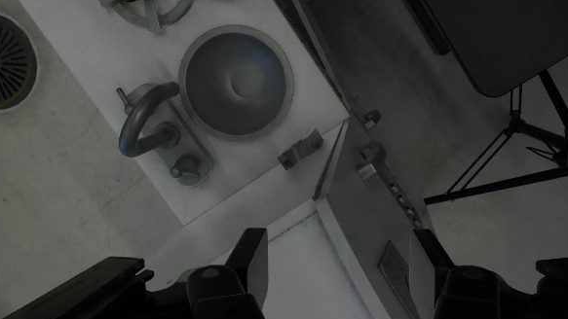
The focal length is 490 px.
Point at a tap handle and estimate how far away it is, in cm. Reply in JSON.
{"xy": [188, 163], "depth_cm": 68.6}
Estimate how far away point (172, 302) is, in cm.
11.4
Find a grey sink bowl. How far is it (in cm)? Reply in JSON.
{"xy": [213, 79], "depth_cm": 74.9}
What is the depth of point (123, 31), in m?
0.698
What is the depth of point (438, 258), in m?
0.135
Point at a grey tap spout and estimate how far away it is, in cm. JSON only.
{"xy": [168, 88], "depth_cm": 58.4}
